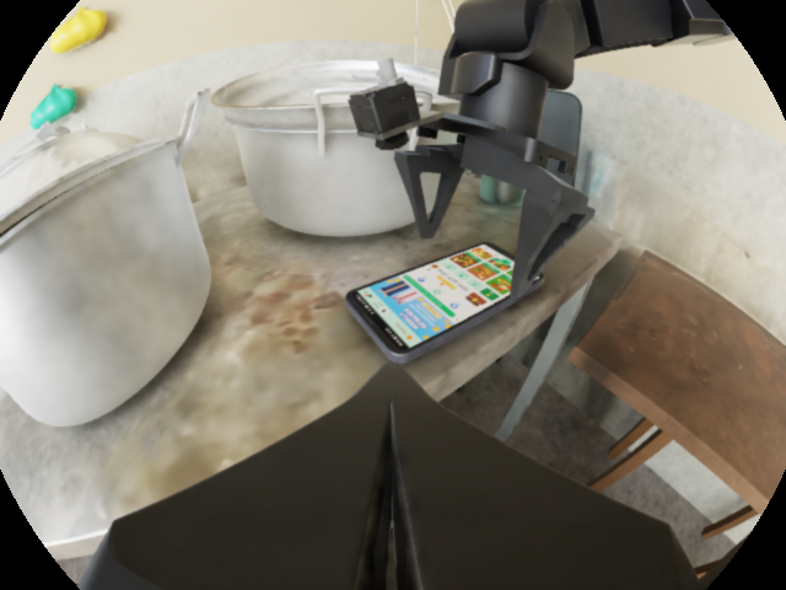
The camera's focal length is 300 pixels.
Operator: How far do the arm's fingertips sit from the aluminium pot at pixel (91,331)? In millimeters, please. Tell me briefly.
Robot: About 173 millimetres.
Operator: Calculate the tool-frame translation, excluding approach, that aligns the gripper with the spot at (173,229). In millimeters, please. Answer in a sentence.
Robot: Slide 152 millimetres left and 39 millimetres up.
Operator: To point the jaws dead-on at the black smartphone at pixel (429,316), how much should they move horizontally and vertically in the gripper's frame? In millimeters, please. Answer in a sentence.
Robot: Move the gripper 26 millimetres right and 33 millimetres down.
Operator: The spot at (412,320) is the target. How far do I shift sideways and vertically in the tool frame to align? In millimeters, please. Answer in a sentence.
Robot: The sideways and vertical offset from the gripper's axis to the spot at (412,320) is 13 millimetres right and 34 millimetres down.
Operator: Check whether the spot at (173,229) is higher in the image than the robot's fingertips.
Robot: Yes.
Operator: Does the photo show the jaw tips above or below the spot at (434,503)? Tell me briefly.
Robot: In the photo, the jaw tips are above the spot at (434,503).
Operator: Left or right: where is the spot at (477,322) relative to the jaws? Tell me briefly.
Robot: The spot at (477,322)? right.
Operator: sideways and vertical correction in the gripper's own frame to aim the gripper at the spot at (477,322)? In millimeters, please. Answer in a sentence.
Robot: To center the spot at (477,322) on the tool axis, the gripper moves 61 millimetres right and 38 millimetres down.
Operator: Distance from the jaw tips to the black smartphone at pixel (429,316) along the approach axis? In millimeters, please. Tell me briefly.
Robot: Estimated 120 millimetres.
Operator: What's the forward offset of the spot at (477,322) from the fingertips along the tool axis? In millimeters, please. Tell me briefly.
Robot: Something like 120 millimetres.
